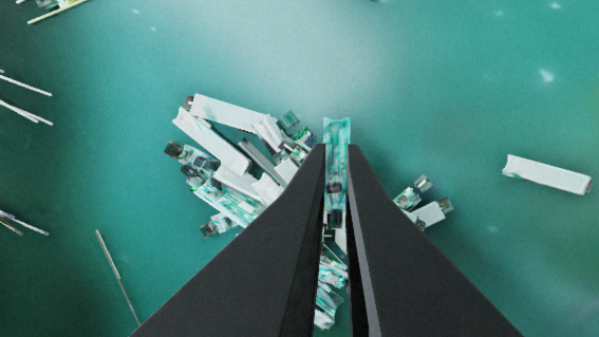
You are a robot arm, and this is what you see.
How far does the loose circuit board seen at (544, 174) lie from the point of view of this shot? Report lengths in millimeters. Return JSON. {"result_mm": 145}
Looking down from my wrist, is the loose circuit board seen at (544, 174) off to my left? Return JSON. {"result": false}
The green circuit board seen at (202, 188) — left of the gripper or not? Return JSON. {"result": true}
How far forward along the gripper's pointing direction does the green circuit board seen at (202, 188) sit relative to the gripper's fingertips? Report lengths in millimeters. Return JSON. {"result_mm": 11}
